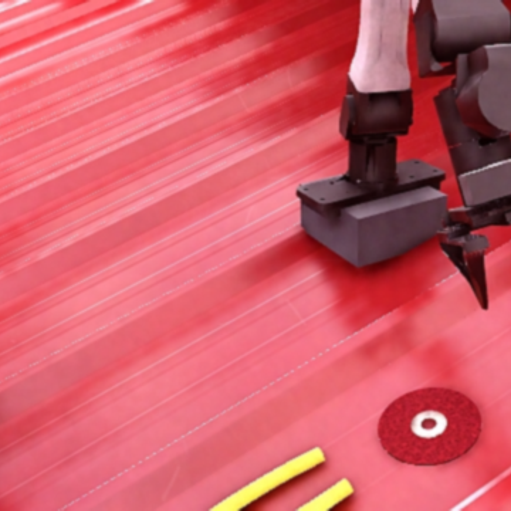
gripper opening for the cutting disc seen at (450,416) (centimeters) = 10.4
